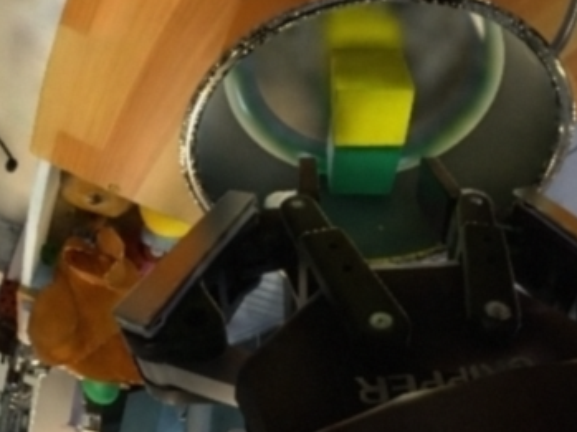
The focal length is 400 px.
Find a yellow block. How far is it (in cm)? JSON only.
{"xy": [384, 88], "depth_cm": 14.0}
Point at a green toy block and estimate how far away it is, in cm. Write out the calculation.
Location: (356, 164)
Edges: (327, 152), (401, 152)
Size in the image = 401 − 327 = 74 px
Physical size ≈ 3.2 cm
Depth = focal length × physical size ÷ size in the image = 400 × 3.2 ÷ 74 = 17.3 cm
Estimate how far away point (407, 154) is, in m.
0.20
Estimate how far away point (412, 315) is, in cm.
8.2
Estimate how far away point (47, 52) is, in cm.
76.6
